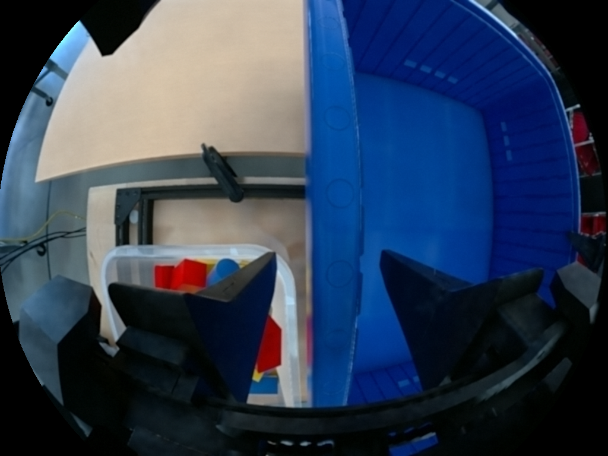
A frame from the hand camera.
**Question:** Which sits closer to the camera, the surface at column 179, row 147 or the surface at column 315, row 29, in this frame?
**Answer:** Between the surface at column 315, row 29 and the surface at column 179, row 147, the nearer to the camera turns out to be the surface at column 315, row 29.

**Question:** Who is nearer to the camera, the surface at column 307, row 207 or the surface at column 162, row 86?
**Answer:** Depth-wise, of the surface at column 307, row 207 and the surface at column 162, row 86, the nearer is the surface at column 307, row 207.

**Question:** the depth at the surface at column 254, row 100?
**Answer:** The camera's distance to the surface at column 254, row 100 comes out to 29.8cm.

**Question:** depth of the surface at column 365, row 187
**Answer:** The depth of the surface at column 365, row 187 is 28.3cm.

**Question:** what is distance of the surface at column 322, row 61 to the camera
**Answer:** The range from the camera to the surface at column 322, row 61 is 7.2cm.

